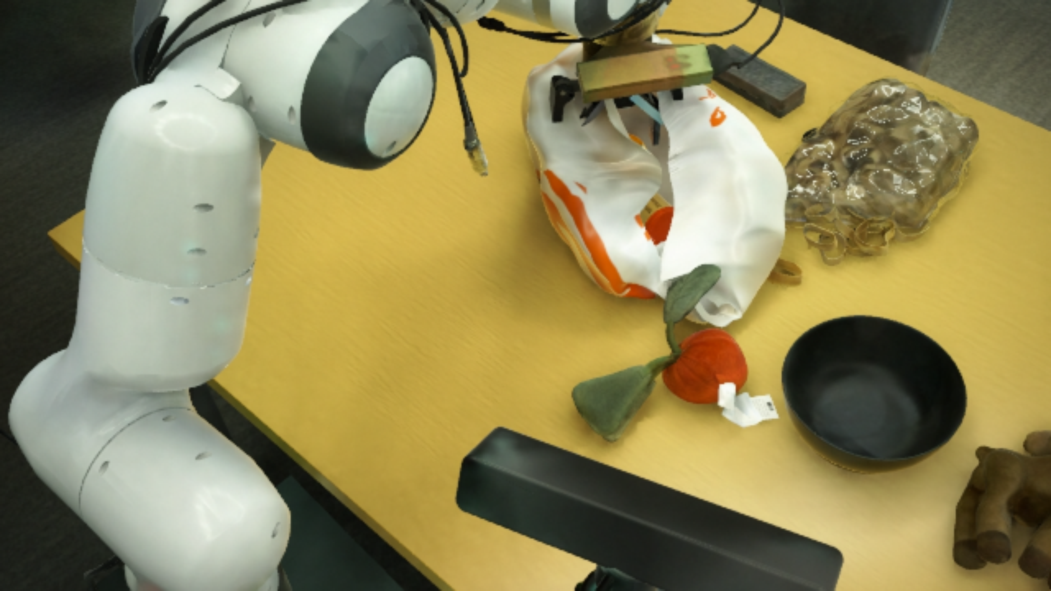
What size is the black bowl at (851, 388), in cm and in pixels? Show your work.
Actual size ~ 16.9 cm
Opposite edges: (783, 394), (967, 394)
Size in the image = 967 - 783 = 184 px
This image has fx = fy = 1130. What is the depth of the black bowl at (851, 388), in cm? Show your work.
Depth = focal length * actual size / size in the image = 1130 * 16.9 / 184 = 103.8 cm
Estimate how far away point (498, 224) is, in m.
1.343
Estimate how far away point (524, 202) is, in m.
1.364
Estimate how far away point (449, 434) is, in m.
1.148
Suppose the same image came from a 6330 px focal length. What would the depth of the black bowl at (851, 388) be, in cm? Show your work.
Depth = focal length * actual size / size in the image = 6330 * 16.9 / 184 = 581.4 cm
